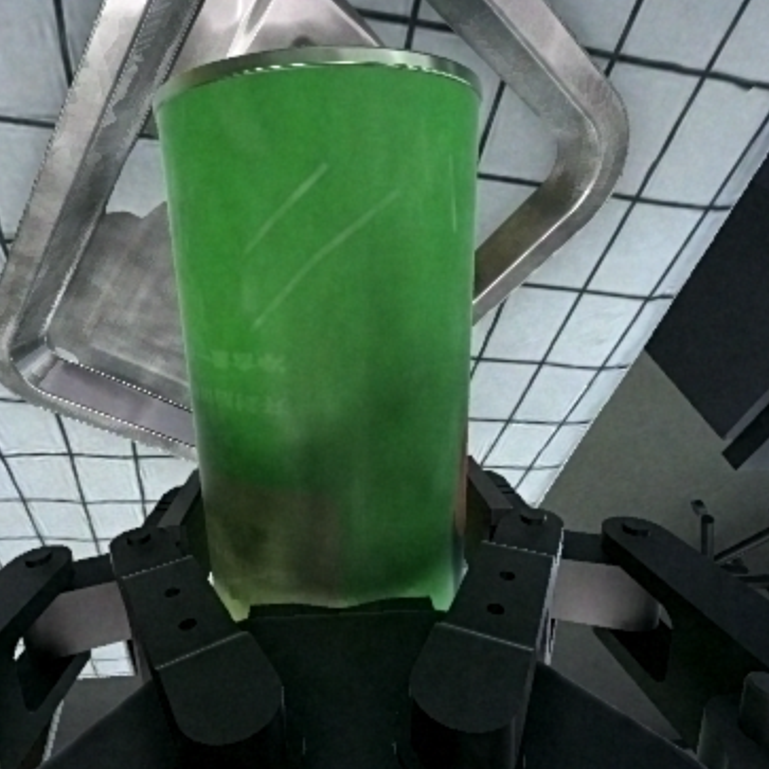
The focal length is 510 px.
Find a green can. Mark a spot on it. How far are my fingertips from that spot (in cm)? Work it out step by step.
Where the fingertips would meet: at (333, 492), depth ≈ 15.3 cm
Green can: at (363, 354), depth ≈ 9.1 cm
Forward = object depth − fingertip depth = 9.1 − 15.3 = -6.2 cm
Right of the fingertips ≈ 0.4 cm
Down from the fingertips ≈ -3.6 cm
Distance = √(forward² + right² + down²) = √((-6.2)² + 0.4² + (-3.6)²) = 7.2 cm
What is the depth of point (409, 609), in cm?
8.5
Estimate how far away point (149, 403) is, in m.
0.275
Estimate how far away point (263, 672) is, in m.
0.061
